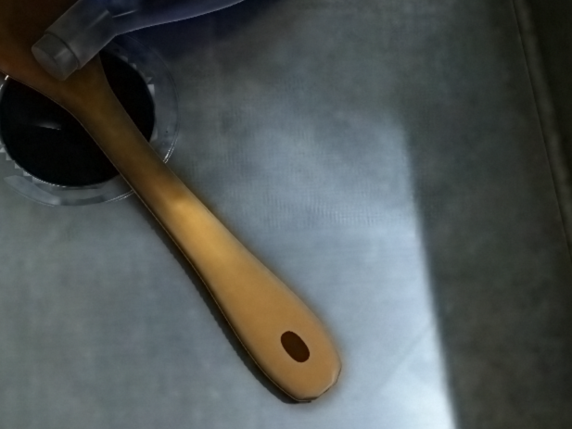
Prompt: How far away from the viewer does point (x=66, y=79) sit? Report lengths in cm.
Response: 60.6

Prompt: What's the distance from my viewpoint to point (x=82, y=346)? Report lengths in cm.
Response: 56.0

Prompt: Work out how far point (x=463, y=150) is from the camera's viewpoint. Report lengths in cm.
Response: 62.7

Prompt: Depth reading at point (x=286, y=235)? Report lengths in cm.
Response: 59.8

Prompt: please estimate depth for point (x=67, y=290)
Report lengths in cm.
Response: 57.1

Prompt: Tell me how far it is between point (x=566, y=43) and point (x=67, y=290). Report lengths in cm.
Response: 30.3

